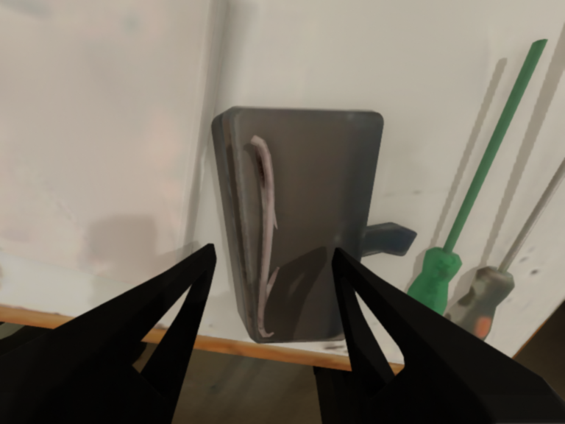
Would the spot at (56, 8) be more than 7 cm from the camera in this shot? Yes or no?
Yes

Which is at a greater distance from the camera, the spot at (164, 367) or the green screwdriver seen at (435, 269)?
The green screwdriver seen at (435, 269), I'd say.

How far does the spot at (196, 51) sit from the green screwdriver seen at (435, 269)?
They're about 20.5 cm apart.

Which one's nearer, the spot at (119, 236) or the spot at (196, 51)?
The spot at (196, 51) is closer to the camera.

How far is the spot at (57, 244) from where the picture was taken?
Its depth is about 13.1 cm.

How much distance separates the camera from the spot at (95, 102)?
The depth is 10.0 cm.

